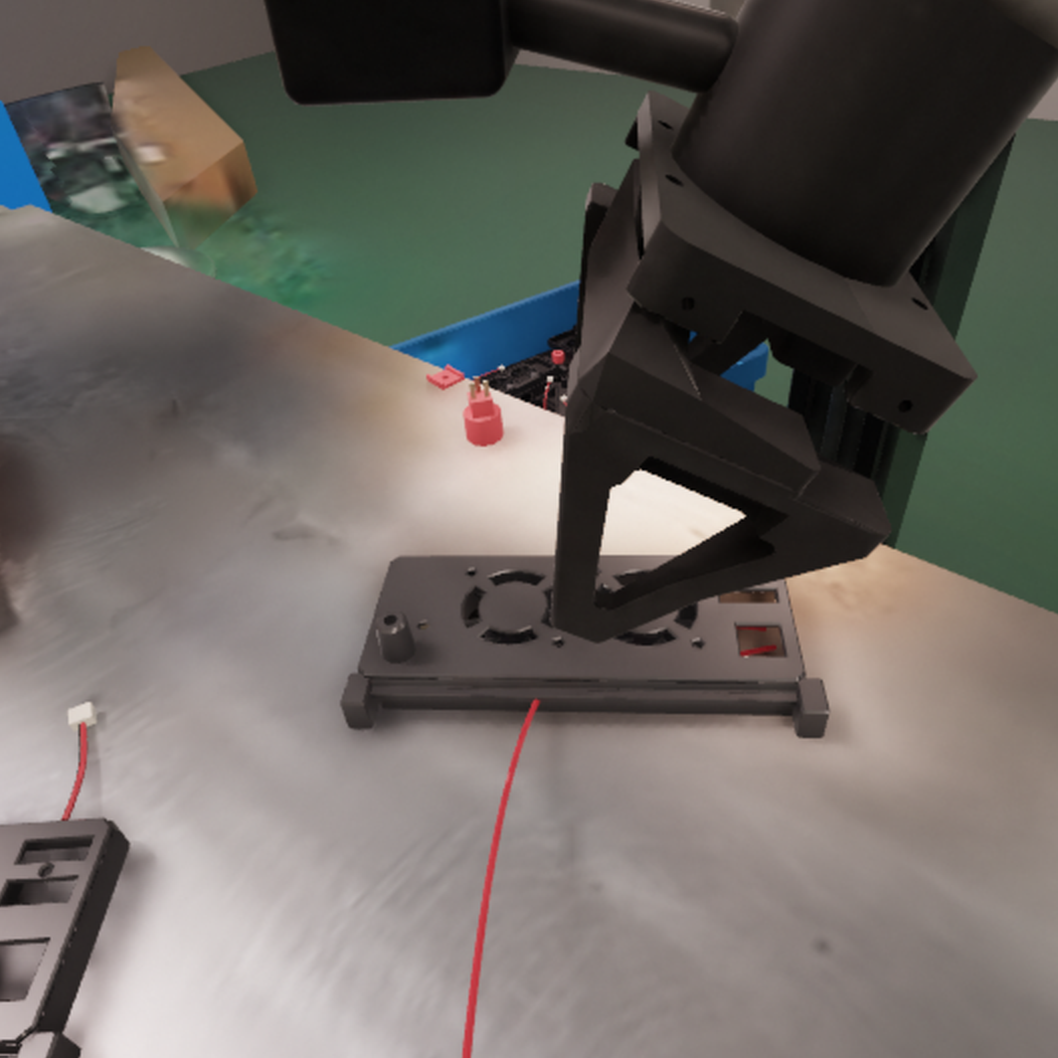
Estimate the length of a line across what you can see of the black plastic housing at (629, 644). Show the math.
True size ≈ 13.2 cm
Opposite edges: (366, 640), (800, 648)
Size in pixels = √((800 − 366)² + (648 − 640)²) = 434 px
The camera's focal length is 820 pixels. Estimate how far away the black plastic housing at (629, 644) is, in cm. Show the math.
Depth = focal length × true size ÷ size in pixels = 820 × 13.2 ÷ 434 = 24.9 cm
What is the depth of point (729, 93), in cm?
15.3
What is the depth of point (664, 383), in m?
0.138
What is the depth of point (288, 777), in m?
0.245
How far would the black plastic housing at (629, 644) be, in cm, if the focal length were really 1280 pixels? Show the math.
Depth = focal length × true size ÷ size in pixels = 1280 × 13.2 ÷ 434 = 38.9 cm
